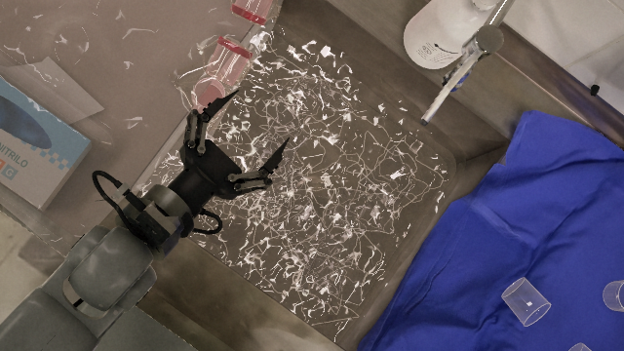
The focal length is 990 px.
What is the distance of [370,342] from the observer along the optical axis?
139.6 centimetres

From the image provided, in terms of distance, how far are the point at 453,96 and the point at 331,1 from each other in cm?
22.6

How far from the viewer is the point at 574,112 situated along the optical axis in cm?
147.8

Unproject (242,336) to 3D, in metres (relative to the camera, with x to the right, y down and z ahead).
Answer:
(-0.095, 0.219, 1.344)

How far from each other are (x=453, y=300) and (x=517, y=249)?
123 mm

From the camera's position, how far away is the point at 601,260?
1.457 meters

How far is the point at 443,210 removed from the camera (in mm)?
1565

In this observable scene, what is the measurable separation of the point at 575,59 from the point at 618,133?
0.177m

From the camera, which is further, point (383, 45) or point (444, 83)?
point (383, 45)

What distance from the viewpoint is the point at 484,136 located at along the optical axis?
1502mm

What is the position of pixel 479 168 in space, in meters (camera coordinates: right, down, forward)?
(0.260, -0.011, 1.535)

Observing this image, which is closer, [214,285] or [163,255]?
[163,255]

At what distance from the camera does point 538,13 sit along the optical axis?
4.223ft

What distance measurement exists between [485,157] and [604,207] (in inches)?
7.71

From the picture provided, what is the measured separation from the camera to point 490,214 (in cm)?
143.2

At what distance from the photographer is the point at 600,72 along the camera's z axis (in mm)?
1322

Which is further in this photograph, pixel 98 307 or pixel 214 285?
pixel 214 285

